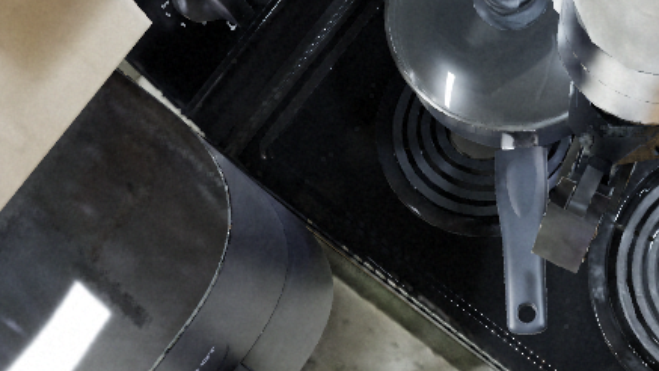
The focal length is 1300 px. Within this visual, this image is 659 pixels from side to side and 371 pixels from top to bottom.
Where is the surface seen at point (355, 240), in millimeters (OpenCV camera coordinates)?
(21, 45, 1050)

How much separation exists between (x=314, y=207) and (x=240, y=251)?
0.22 m

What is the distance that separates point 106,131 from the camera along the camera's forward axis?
859 mm

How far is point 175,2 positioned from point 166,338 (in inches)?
9.09

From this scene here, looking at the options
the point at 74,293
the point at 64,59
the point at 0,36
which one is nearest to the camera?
the point at 0,36

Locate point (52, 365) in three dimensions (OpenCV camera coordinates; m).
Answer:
(-0.177, 0.115, 0.827)

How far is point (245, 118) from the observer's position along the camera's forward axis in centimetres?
109.1

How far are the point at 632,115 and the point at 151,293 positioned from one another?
36.8 cm

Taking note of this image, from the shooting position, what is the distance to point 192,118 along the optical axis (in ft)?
3.34

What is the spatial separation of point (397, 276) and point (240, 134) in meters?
0.18

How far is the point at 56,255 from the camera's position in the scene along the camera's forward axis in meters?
0.84

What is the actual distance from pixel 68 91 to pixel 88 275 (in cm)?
33.2

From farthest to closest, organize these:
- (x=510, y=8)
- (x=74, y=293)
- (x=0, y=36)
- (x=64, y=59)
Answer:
(x=510, y=8) → (x=74, y=293) → (x=64, y=59) → (x=0, y=36)

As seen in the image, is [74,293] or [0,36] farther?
[74,293]

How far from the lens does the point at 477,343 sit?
1009 mm

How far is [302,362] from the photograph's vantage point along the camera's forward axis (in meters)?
1.06

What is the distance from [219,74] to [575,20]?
47.0cm

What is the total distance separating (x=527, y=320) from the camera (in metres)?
1.01

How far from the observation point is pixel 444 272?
103.7 cm

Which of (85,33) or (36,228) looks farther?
(36,228)

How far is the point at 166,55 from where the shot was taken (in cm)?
91.0

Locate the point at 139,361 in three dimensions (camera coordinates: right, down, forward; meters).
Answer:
(-0.120, 0.111, 0.818)

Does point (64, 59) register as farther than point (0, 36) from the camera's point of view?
Yes
